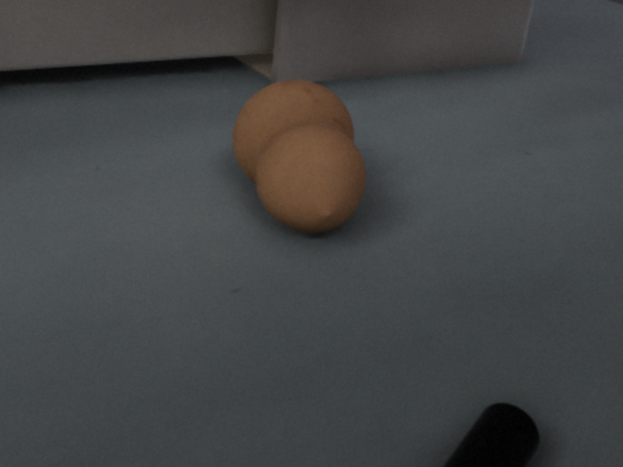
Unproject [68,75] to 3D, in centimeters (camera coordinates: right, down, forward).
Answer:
(-10.0, -6.6, 34.5)

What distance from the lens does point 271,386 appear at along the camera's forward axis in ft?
0.604

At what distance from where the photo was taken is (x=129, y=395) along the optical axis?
178mm

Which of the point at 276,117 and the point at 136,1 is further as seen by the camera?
the point at 136,1

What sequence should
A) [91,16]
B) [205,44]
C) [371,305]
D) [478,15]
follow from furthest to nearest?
[478,15] > [205,44] > [91,16] > [371,305]

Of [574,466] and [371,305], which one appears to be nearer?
[574,466]

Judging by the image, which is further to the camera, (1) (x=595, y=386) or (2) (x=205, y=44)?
(2) (x=205, y=44)

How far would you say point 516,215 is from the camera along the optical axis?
0.894 feet

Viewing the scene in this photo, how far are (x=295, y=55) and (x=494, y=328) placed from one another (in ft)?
0.630

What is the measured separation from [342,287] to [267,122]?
0.059 meters

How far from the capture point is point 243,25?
1.182 feet

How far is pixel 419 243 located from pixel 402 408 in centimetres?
7.8

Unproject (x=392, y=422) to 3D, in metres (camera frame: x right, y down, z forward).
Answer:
(0.018, 0.041, 0.177)

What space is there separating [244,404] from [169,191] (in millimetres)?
102

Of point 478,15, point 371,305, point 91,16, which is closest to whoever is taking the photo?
point 371,305

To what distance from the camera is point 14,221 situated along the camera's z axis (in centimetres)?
23.7

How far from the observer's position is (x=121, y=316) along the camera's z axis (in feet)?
0.664

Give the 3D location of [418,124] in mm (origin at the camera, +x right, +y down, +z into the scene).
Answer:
(46, -47, 341)

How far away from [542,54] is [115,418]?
38.4 cm

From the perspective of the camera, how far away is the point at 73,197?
0.252m

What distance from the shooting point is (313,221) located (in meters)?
0.233

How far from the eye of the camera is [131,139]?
0.295 m

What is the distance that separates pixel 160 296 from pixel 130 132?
107 mm
